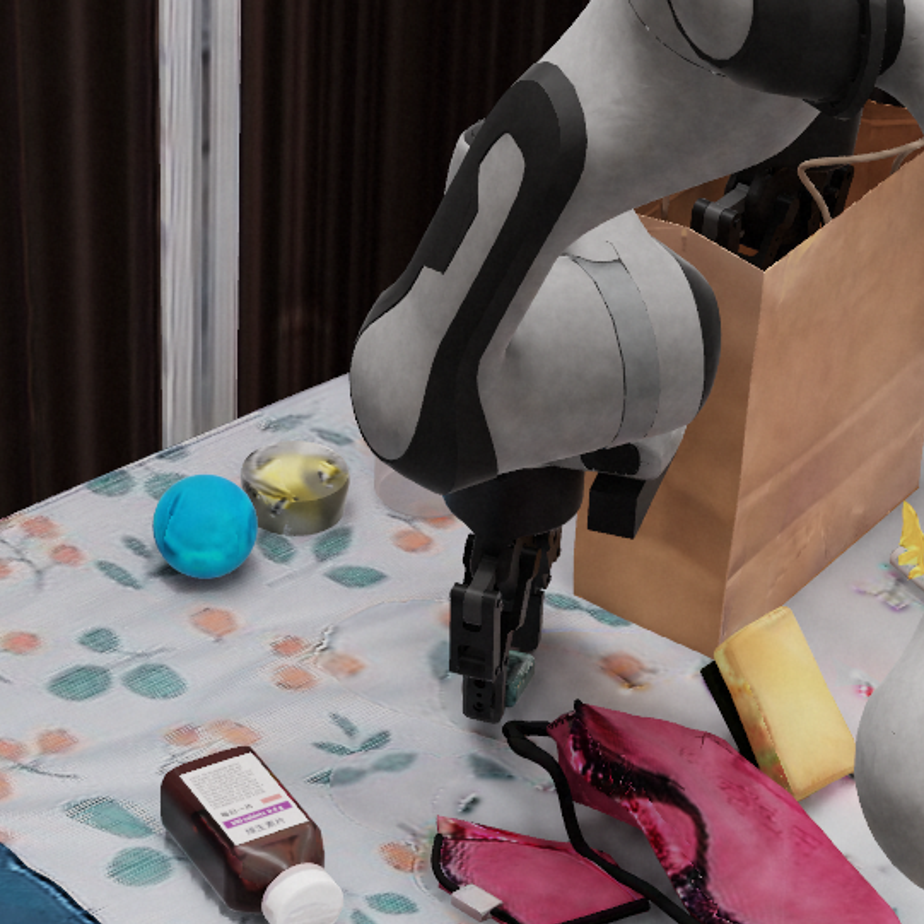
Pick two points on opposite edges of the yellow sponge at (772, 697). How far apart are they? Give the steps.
Real size: about 9.5 cm
Edge pixels: (739, 630), (819, 789)
Size in the image = sqrt((819 - 739)^2 + (789 - 630)^2) = 178 px
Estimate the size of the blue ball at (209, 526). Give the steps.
Real size: about 5.9 cm
Edge pixels: (152, 526), (257, 526)
Size in the image = 257 - 152 = 105 px
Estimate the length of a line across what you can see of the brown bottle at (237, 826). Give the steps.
Real size: about 6.0 cm
Edge pixels: (193, 862), (285, 789)
Size in the image = sqrt((285 - 193)^2 + (862 - 789)^2) = 117 px
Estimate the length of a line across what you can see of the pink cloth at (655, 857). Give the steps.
Real size: about 22.4 cm
Edge pixels: (433, 838), (862, 875)
Size in the image = sqrt((862 - 433)^2 + (875 - 838)^2) = 431 px
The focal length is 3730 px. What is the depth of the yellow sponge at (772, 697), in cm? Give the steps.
Distance from the camera = focal length * real size / size in the image = 3730 * 9.5 / 178 = 199.1 cm
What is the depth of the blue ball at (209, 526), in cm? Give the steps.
Distance from the camera = focal length * real size / size in the image = 3730 * 5.9 / 105 = 209.6 cm
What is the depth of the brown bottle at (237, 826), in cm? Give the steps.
Distance from the camera = focal length * real size / size in the image = 3730 * 6.0 / 117 = 191.3 cm
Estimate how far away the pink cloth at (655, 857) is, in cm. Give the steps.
Distance from the camera = focal length * real size / size in the image = 3730 * 22.4 / 431 = 193.9 cm
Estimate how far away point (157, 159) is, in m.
2.312
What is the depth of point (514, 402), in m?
1.752
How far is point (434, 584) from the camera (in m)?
2.121
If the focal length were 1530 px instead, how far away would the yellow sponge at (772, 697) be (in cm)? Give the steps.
Distance from the camera = focal length * real size / size in the image = 1530 * 9.5 / 178 = 81.7 cm
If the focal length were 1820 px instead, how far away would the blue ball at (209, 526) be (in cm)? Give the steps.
Distance from the camera = focal length * real size / size in the image = 1820 * 5.9 / 105 = 102.3 cm
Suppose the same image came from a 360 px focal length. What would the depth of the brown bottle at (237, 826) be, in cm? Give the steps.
Distance from the camera = focal length * real size / size in the image = 360 * 6.0 / 117 = 18.5 cm
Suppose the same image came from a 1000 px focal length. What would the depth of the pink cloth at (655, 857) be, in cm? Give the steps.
Distance from the camera = focal length * real size / size in the image = 1000 * 22.4 / 431 = 52.0 cm
